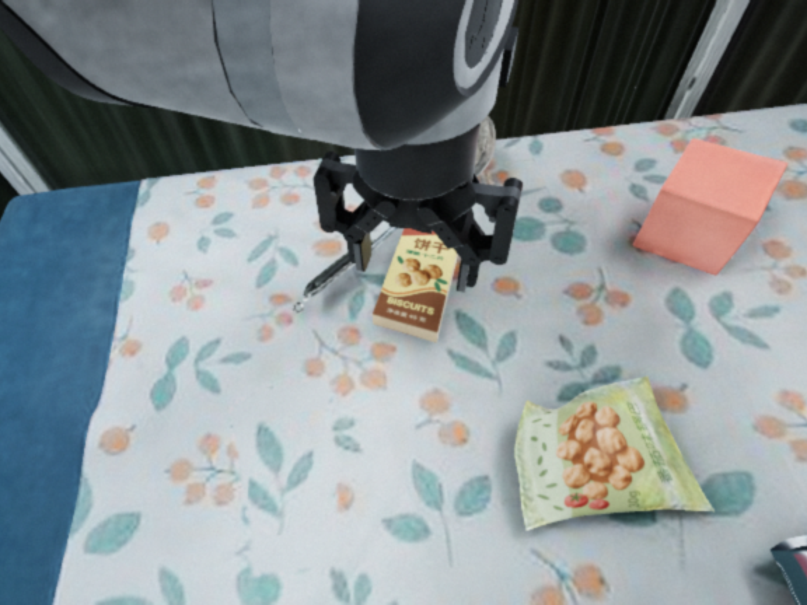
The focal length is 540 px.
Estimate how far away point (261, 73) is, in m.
0.162
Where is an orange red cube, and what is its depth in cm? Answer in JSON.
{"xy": [723, 203], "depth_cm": 41.6}
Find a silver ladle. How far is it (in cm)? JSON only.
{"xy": [335, 273], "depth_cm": 47.2}
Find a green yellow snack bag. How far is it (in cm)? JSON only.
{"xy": [625, 434], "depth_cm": 36.4}
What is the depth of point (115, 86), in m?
0.203
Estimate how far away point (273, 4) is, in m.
0.147
